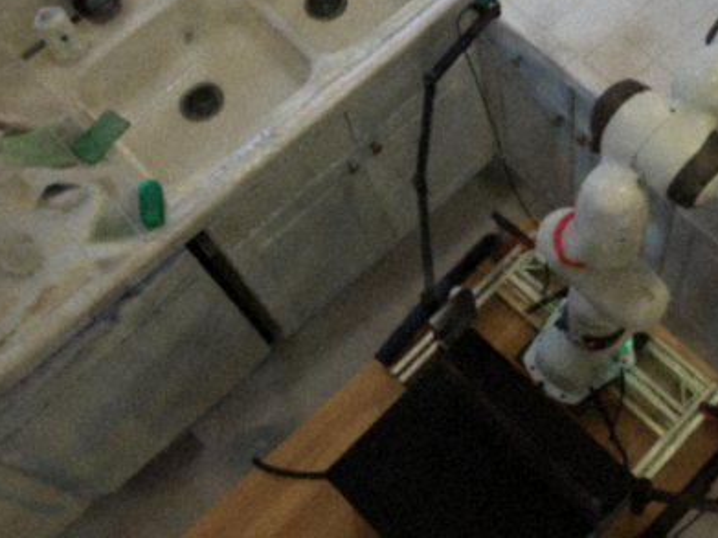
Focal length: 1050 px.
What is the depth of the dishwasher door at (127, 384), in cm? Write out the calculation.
True size ≈ 60.4 cm
Opposite edges: (25, 471), (229, 298)
Size in the image = √((229 − 25)² + (471 − 298)²) = 267 px
Distance from the camera = focal length × true size ÷ size in the image = 1050 × 60.4 ÷ 267 = 237.5 cm
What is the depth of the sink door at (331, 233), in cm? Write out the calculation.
True size ≈ 39.4 cm
Opposite edges: (257, 295), (376, 197)
Size in the image = √((376 − 257)² + (295 − 197)²) = 154 px
Distance from the camera = focal length × true size ÷ size in the image = 1050 × 39.4 ÷ 154 = 268.6 cm
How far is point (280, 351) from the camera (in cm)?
305.0
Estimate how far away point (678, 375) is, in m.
2.032
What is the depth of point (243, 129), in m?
2.544
